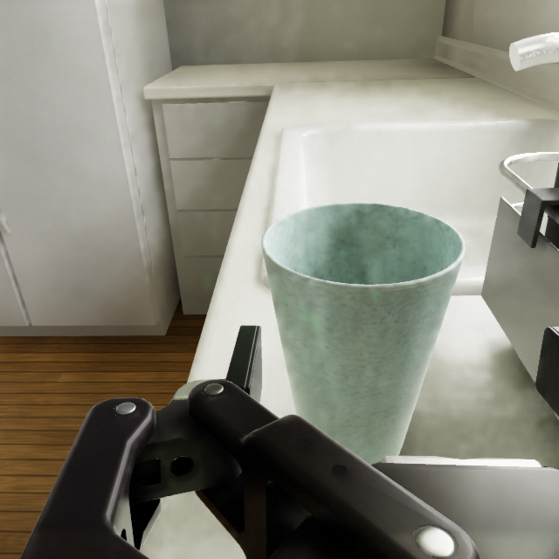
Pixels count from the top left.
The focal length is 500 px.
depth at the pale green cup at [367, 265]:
270 millimetres.
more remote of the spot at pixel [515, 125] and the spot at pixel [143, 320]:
The spot at pixel [143, 320].
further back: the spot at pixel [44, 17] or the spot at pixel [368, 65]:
The spot at pixel [368, 65].
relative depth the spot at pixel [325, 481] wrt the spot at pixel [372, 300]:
-108 millimetres.
